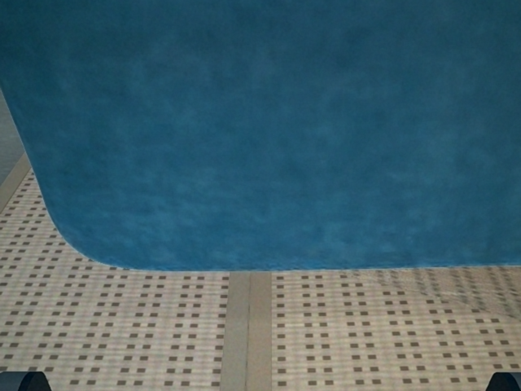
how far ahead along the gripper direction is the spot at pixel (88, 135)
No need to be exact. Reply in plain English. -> About 9 inches.
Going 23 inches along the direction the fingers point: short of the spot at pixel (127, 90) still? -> No.
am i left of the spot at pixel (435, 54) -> Yes.
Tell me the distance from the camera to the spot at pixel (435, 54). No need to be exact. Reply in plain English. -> It's 12 inches away.
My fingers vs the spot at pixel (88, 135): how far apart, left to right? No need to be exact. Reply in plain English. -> About 5 inches left.
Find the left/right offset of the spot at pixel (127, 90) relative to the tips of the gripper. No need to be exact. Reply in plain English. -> Roughly 3 inches left.
